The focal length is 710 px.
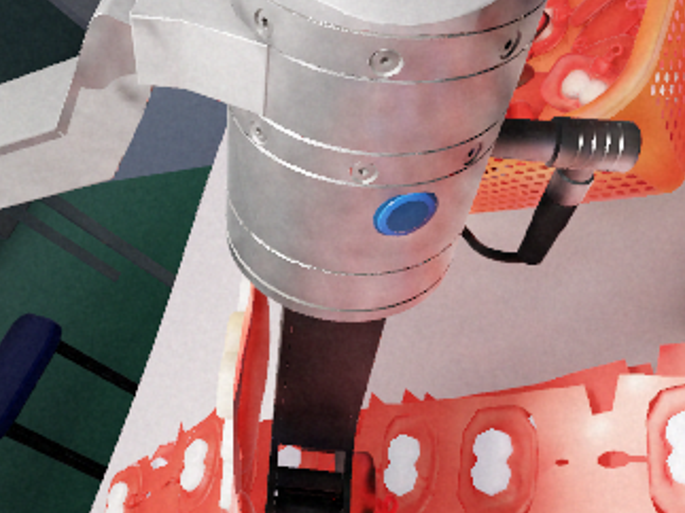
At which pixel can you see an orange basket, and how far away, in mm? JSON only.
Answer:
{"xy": [660, 153], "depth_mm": 365}

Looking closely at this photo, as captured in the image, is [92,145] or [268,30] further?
[92,145]

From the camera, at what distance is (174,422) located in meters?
0.571

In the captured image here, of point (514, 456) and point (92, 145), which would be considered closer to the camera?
point (92, 145)

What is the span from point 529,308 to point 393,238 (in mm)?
284

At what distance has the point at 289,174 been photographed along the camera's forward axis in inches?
5.32

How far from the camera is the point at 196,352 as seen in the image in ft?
1.994

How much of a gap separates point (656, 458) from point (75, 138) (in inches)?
8.58

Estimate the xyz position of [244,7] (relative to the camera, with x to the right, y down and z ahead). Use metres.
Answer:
(-0.017, -0.043, 0.120)

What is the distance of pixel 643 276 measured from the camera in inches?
14.92

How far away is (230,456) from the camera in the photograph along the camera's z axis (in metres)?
0.234

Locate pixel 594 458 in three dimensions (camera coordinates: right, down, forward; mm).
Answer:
(87, 71, 270)

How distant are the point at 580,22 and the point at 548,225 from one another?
359 mm

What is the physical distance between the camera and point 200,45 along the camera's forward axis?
124 millimetres

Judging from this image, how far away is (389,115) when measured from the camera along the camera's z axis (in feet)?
0.396

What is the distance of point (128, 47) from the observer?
0.413 ft

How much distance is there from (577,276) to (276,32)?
321 mm

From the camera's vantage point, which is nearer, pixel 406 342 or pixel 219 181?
pixel 406 342
